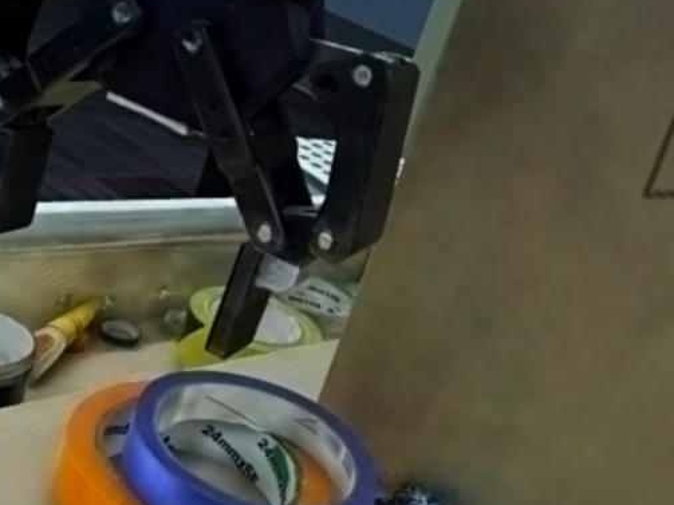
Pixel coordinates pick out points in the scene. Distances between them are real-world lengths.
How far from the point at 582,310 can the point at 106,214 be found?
0.50 m

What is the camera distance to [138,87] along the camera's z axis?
30.3 centimetres

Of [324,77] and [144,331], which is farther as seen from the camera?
[144,331]

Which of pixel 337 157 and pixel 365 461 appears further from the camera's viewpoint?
pixel 365 461

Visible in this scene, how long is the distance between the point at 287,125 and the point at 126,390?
0.508 ft

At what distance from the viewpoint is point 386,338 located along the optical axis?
0.45 meters

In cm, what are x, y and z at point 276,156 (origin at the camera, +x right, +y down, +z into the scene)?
(-1.8, -2.9, 30.0)

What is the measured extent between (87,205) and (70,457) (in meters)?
0.46

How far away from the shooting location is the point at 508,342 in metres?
0.41

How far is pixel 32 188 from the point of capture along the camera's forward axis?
345 millimetres

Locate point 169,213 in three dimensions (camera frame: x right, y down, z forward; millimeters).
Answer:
(-141, -33, 857)

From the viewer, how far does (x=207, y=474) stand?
0.42 meters

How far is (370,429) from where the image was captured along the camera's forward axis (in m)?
0.46

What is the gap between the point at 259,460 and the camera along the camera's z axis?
1.390 ft

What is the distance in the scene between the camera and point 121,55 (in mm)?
303

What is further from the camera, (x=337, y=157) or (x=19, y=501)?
(x=19, y=501)

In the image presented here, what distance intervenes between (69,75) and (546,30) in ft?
0.61
